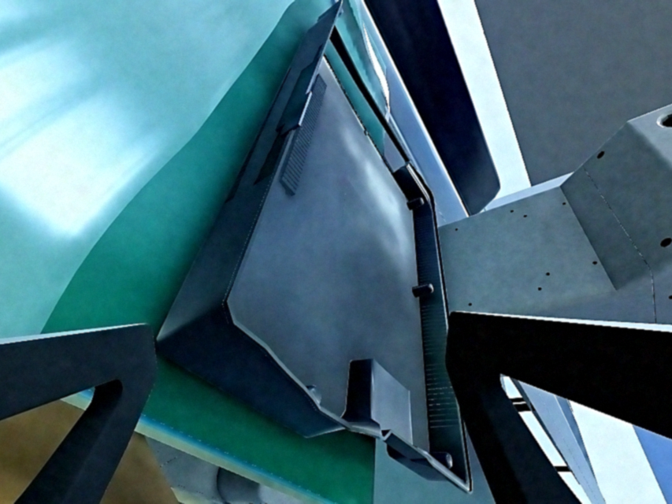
> Give me the range from the camera to the spot at pixel <522, 299>. Measure in cm.
The distance from the camera to the spot at pixel <522, 299> is 41.4 cm.
> the depth at the black housing located at <319, 320> (cm)?
Looking through the camera, the black housing located at <319, 320> is about 24.5 cm away.
> How far is the spot at pixel <12, 399> from me, looking through this camera (cm)?
The distance from the camera to the spot at pixel <12, 399> is 4.6 cm.
> What's the z-distance of the spot at pixel <351, 242> from the camera (cm)?
The camera is separated from the spot at pixel <351, 242> by 33.2 cm.
